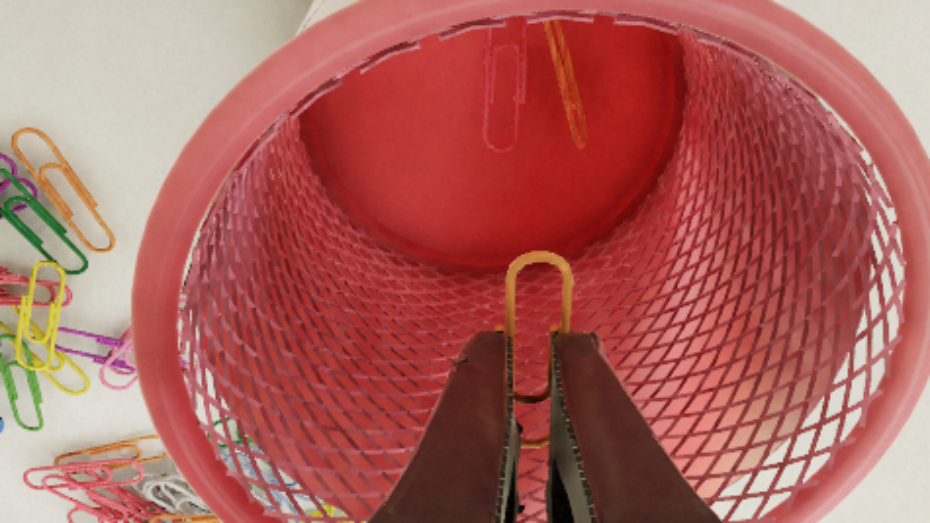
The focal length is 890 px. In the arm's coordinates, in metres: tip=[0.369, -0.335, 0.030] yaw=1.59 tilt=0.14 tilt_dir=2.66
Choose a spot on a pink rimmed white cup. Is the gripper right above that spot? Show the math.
Pink rimmed white cup: at (737, 257)
Spot straight below the gripper: (488, 96)
Gap right in the image ≈ 0.040 m
Gap up in the image ≈ -0.014 m
Image right, in the arm's axes = (cos(yaw), sin(yaw)) = (cos(1.59), sin(1.59)) = (-0.019, 1.000)
Image up, in the arm's axes = (-sin(yaw), cos(yaw)) = (-1.000, -0.019)
Move = gap right × image right + gap up × image up = 0.040 × (-0.019, 1.000) + (-0.014) × (-1.000, -0.019) = (0.013, 0.040) m
Goal = tip + move = (0.369, -0.335) + (0.013, 0.040) = (0.382, -0.295) m
Length of the move = √(0.013² + 0.040²) = 0.042 m
Lined up (within 0.02 m)? 0.042 ≥ 0.02, so no
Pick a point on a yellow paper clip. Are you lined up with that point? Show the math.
Yellow paper clip: at (51, 326)
Spot straight below the gripper: (488, 96)
Gap right in the image ≈ -0.099 m
Gap up in the image ≈ -0.053 m
Image right, in the arm's axes = (cos(yaw), sin(yaw)) = (cos(1.59), sin(1.59)) = (-0.019, 1.000)
Image up, in the arm's axes = (-sin(yaw), cos(yaw)) = (-1.000, -0.019)
Move = gap right × image right + gap up × image up = -0.099 × (-0.019, 1.000) + (-0.053) × (-1.000, -0.019) = (0.055, -0.098) m
Goal = tip + move = (0.369, -0.335) + (0.055, -0.098) = (0.424, -0.433) m
Length of the move = √(0.055² + (-0.098)²) = 0.112 m
Lined up (within 0.02 m)? 0.112 ≥ 0.02, so no
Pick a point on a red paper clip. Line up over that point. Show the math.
Red paper clip: at (91, 467)
Spot straight below the gripper: (488, 96)
Gap right in the image ≈ -0.101 m
Gap up in the image ≈ -0.095 m
Image right, in the arm's axes = (cos(yaw), sin(yaw)) = (cos(1.59), sin(1.59)) = (-0.019, 1.000)
Image up, in the arm's axes = (-sin(yaw), cos(yaw)) = (-1.000, -0.019)
Move = gap right × image right + gap up × image up = -0.101 × (-0.019, 1.000) + (-0.095) × (-1.000, -0.019) = (0.097, -0.099) m
Goal = tip + move = (0.369, -0.335) + (0.097, -0.099) = (0.466, -0.434) m
Length of the move = √(0.097² + (-0.099)²) = 0.139 m
Already lined up (within 0.02 m)? 0.139 ≥ 0.02, so no
